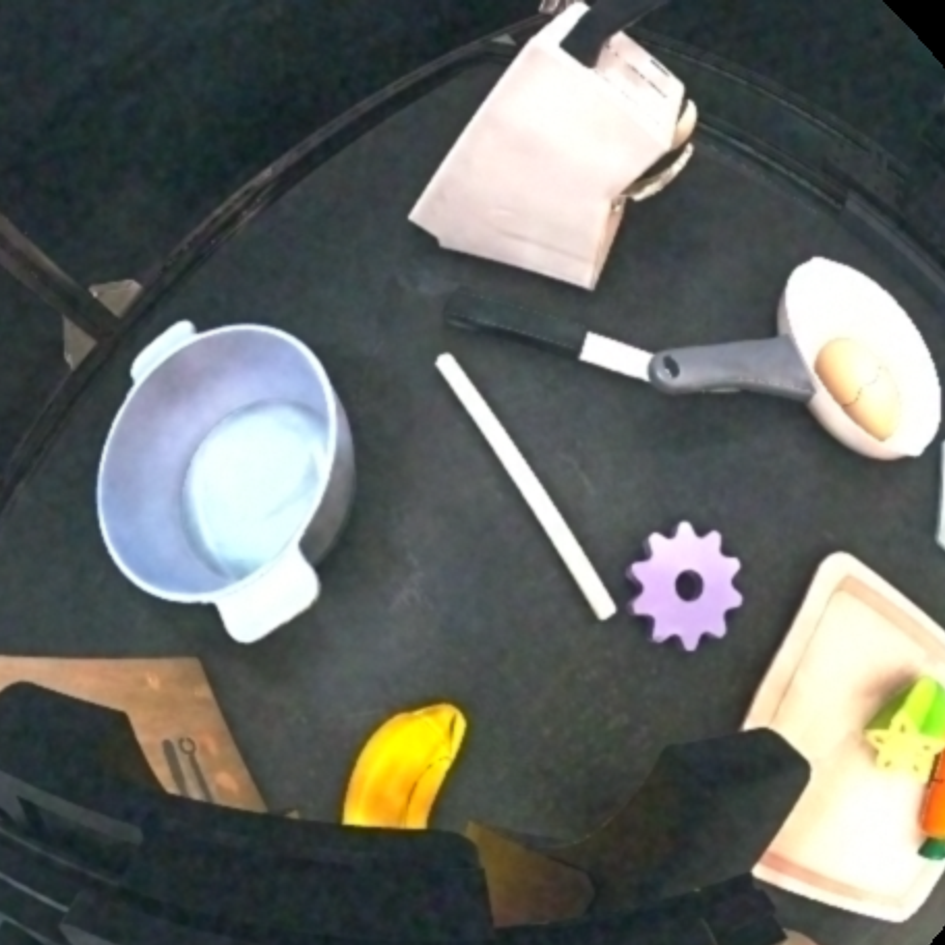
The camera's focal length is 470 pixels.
The gap between the jaw tips and the white frying pan at (805, 326) is about 12.5 in.
The straight-line distance between the gripper tips and the black utensil at (459, 307) is 8.8 in.
Of the two candidates, the white board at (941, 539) and the blue gray bowl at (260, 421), the one nearest the TCP is the blue gray bowl.
The lateral move that lines the hand up with the white block at (550, 152) is 2.6 in right.
Expressed in the hand's own frame, the displacement to the egg at (873, 405) is 8.8 in right, 5.7 in up and 1.4 in forward.
Measured left/right from the fingertips, the spot at pixel (32, 550) sits 9.8 in left.
Aligning the TCP with the spot at pixel (9, 241) requires a shift to the left.
The gripper's remaining advance to be level with the spot at pixel (9, 241) is 3.3 in.
